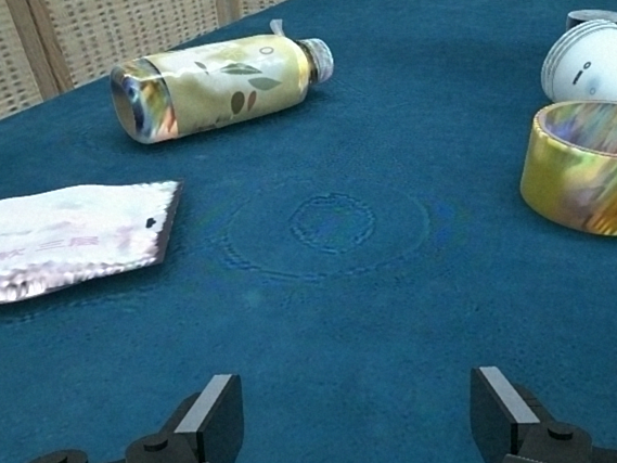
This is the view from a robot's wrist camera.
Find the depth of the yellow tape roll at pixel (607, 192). About 26.2 centimetres.
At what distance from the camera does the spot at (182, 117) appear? About 40.5 centimetres.
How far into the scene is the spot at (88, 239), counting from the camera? About 28.1 centimetres.
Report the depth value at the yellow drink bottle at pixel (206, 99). About 40.8 centimetres.
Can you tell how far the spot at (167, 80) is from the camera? About 39.3 centimetres.
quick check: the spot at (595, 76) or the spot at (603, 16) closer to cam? The spot at (595, 76).
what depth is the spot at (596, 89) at About 35.7 centimetres.
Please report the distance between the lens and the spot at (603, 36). About 37.5 centimetres.
